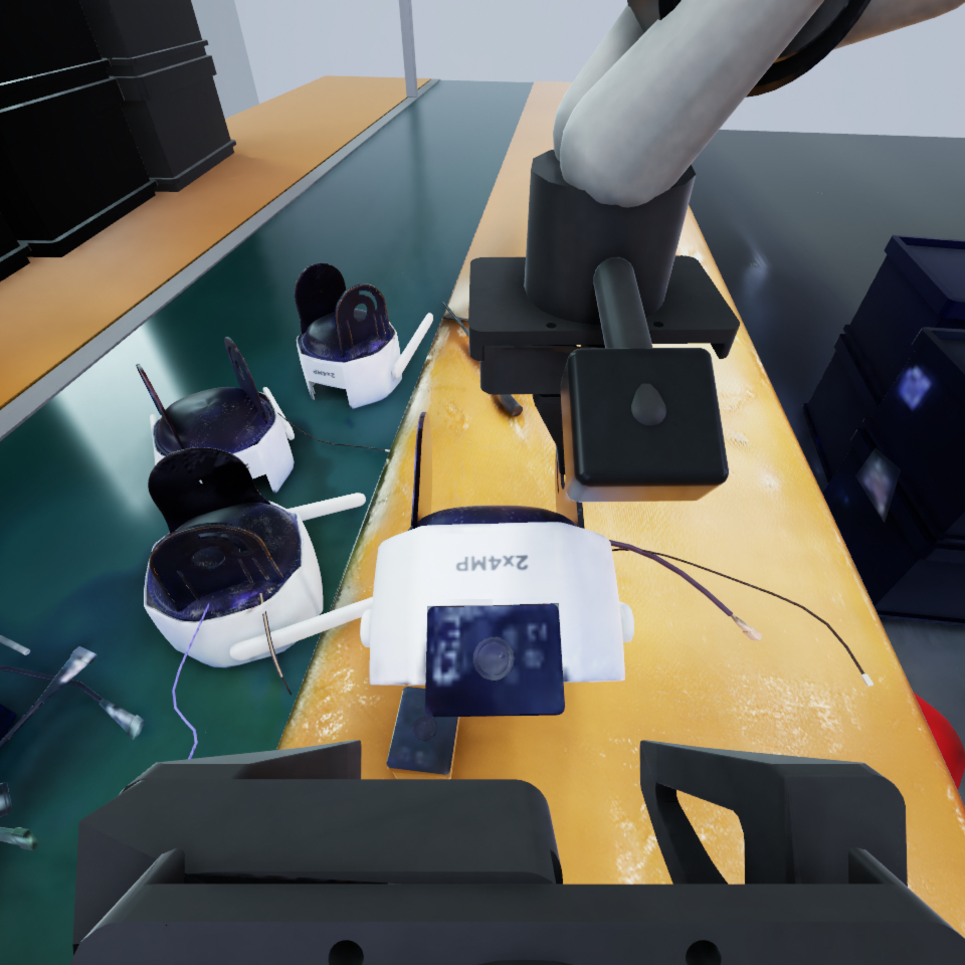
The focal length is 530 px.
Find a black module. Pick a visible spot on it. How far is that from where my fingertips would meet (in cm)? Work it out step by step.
Where the fingertips would meet: at (500, 762), depth: about 16.0 cm
Black module: at (489, 643), depth: about 20.5 cm
Ahead = object depth - fingertip depth = 20.5 - 16.0 = 4.5 cm
Right of the fingertips: about -0.3 cm
Down from the fingertips: about -2.2 cm
Distance = sqrt(ahead^2 + right^2 + down^2) = sqrt(4.5^2 + (-0.3)^2 + (-2.2)^2) = 5.0 cm
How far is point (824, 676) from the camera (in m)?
0.41
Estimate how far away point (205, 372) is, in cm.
71.2
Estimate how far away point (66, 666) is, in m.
0.36
